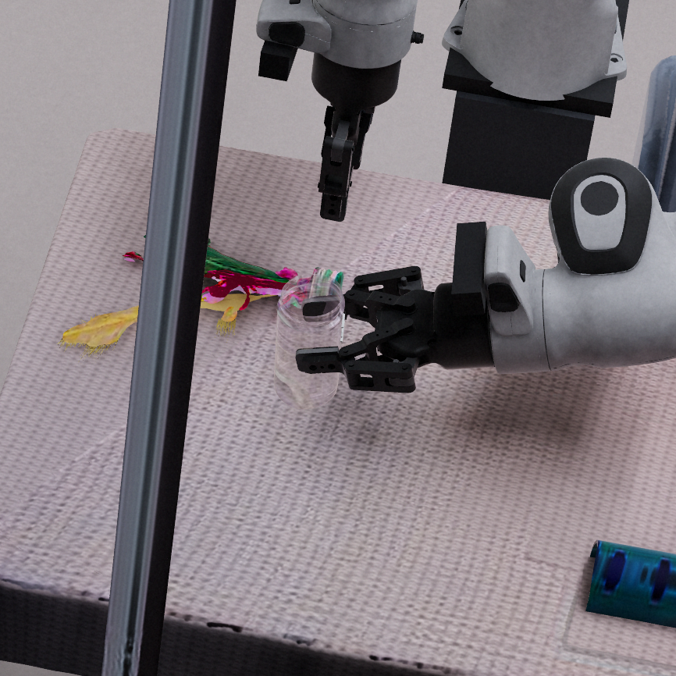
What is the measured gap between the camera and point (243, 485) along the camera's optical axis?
277.5cm

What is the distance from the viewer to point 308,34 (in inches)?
107.38

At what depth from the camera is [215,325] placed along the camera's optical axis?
2927 millimetres

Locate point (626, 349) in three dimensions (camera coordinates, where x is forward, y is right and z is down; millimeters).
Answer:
(2740, 244, 10)

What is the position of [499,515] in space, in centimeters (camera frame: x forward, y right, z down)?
(277.9, 13.9, 15.2)

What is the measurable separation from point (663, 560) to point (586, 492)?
0.134 m

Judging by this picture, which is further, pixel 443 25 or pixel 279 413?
pixel 443 25

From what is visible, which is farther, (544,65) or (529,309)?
(544,65)

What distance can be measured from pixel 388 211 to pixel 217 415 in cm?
34.0

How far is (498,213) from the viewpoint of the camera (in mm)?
3091

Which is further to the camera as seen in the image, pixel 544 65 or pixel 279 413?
pixel 544 65

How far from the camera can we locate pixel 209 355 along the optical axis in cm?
289.6

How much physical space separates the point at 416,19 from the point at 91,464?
1.899 m

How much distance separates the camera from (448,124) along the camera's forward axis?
4385 millimetres

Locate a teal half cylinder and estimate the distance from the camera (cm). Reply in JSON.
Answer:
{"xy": [655, 578], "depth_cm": 269.0}

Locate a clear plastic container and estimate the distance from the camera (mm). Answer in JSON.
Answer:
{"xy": [289, 326], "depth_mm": 2773}

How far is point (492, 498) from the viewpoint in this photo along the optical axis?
2.794m

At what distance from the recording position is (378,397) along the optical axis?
2876 millimetres

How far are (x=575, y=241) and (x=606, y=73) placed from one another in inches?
21.12
